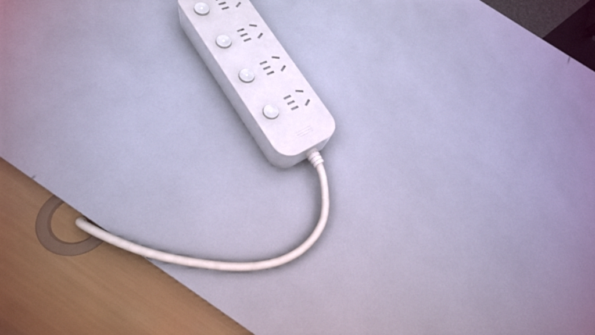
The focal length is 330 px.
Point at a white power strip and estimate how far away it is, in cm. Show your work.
Position in the image: (273, 80)
Edge pixels: (227, 96), (289, 55)
Apparent span = √((289 - 227)² + (96 - 55)²) = 74 px
Real span ≈ 7.3 cm
Depth = focal length × real span / apparent span = 330 × 7.3 / 74 = 32.6 cm
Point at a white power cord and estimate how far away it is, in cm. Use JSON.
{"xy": [181, 261], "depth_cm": 26.4}
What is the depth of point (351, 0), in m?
0.414
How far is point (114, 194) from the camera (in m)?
0.278
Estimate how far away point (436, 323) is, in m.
0.296
